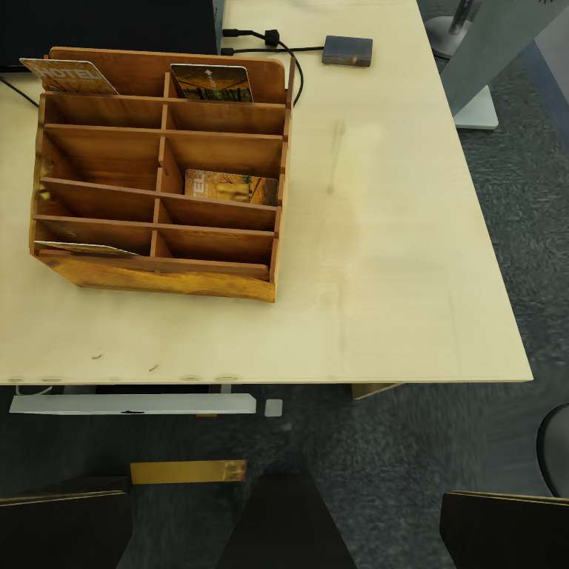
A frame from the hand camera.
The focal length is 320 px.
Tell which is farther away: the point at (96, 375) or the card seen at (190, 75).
point at (96, 375)
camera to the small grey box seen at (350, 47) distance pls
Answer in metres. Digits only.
0.457
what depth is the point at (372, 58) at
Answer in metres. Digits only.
0.464
